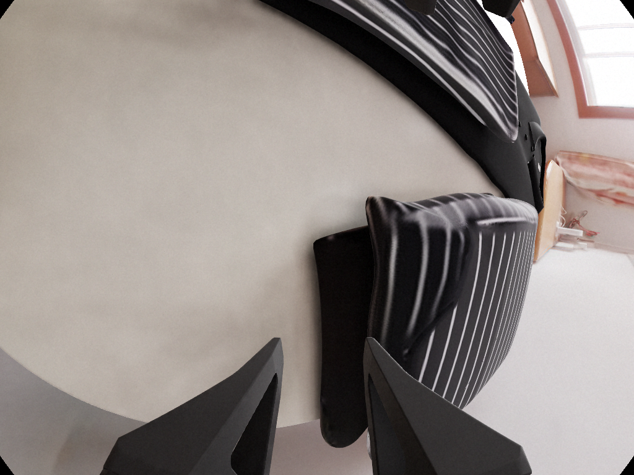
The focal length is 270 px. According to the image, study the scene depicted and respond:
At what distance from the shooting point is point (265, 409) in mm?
81

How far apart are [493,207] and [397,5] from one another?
0.143 metres

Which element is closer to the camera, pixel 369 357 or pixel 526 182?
pixel 369 357

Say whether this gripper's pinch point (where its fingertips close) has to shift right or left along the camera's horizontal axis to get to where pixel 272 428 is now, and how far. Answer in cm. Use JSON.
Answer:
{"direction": "left", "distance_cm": 1.9}

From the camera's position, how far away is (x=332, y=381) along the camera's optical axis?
5.92 inches

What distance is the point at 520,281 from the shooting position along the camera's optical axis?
0.194m

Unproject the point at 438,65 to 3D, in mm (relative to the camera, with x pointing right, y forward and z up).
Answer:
(83, 141, 117)

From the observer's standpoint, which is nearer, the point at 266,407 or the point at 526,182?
the point at 266,407

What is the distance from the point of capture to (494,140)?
0.778ft

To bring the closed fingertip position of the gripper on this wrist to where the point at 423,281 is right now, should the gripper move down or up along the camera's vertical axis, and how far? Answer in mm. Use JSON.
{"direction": "up", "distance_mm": 25}

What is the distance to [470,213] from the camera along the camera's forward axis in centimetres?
13.4

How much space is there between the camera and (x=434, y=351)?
123 mm

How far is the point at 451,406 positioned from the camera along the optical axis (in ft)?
0.154

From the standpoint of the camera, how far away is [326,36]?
12.6cm

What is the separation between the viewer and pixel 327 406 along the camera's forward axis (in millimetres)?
155

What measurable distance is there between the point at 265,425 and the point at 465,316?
119mm

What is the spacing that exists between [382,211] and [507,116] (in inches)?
8.00

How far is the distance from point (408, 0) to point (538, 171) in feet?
1.613

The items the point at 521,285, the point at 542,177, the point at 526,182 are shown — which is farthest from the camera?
the point at 542,177

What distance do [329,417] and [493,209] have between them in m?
0.179

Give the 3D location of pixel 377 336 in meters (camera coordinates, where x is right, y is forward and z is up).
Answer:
(0.032, 0.130, -0.052)

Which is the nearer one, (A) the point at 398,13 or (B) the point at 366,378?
(B) the point at 366,378

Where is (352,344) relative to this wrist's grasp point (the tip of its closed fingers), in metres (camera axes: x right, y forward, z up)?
(0.018, 0.044, -0.017)

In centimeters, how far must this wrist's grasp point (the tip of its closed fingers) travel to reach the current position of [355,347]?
5.4

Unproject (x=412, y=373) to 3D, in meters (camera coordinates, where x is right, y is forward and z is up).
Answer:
(0.051, 0.124, -0.073)

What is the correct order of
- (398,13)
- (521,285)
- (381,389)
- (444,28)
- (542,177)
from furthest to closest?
1. (542,177)
2. (521,285)
3. (444,28)
4. (398,13)
5. (381,389)

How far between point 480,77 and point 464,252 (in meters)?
0.159
